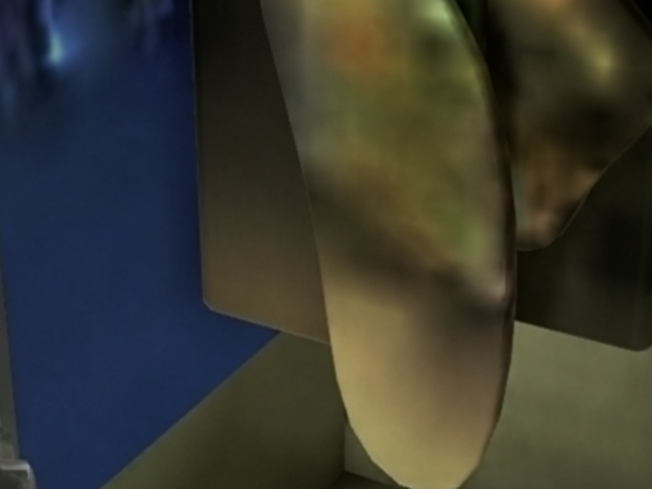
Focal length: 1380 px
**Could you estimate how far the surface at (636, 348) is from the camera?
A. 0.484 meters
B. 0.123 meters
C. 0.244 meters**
C. 0.244 meters

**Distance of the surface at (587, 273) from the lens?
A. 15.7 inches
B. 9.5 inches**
B. 9.5 inches

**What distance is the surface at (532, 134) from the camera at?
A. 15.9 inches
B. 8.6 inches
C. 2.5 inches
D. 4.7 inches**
B. 8.6 inches

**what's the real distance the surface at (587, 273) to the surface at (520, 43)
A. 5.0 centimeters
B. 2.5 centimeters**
A. 5.0 centimeters

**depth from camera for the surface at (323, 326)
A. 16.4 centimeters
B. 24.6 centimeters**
B. 24.6 centimeters

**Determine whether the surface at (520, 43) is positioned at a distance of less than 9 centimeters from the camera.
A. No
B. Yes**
A. No

